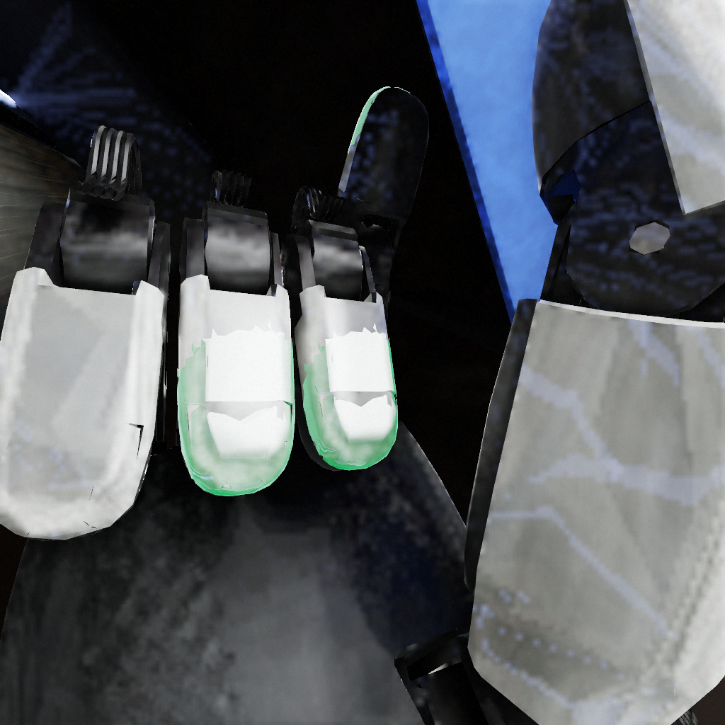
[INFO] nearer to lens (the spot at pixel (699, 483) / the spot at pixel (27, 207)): The spot at pixel (699, 483).
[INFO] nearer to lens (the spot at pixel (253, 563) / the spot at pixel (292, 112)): The spot at pixel (253, 563).
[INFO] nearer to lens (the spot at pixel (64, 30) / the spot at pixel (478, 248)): The spot at pixel (64, 30).
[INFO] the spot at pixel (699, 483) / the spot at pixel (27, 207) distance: 0.32 metres.
